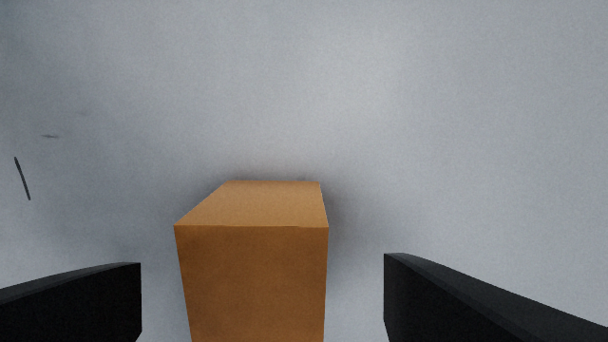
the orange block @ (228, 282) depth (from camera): 2.3 in
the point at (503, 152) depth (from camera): 3.5 in
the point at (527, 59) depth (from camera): 3.2 in
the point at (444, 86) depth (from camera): 3.3 in
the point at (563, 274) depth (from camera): 4.1 in
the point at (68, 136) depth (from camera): 3.5 in
